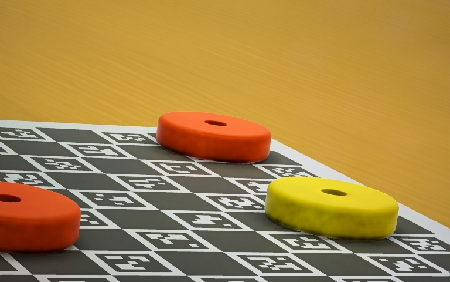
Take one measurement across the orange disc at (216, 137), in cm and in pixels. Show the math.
Physical span ≈ 3.7 cm
Endpoints: (157, 129), (270, 145)
Span in the image = √((270 − 157)² + (145 − 129)²) = 114 px
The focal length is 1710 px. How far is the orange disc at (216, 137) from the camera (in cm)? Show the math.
Distance = focal length × physical span / span in the image = 1710 × 3.7 / 114 = 55.5 cm
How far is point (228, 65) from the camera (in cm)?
77.8
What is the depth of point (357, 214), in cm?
47.3
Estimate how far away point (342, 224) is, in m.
0.472
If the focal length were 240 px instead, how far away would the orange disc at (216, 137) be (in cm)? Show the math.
Distance = focal length × physical span / span in the image = 240 × 3.7 / 114 = 7.8 cm
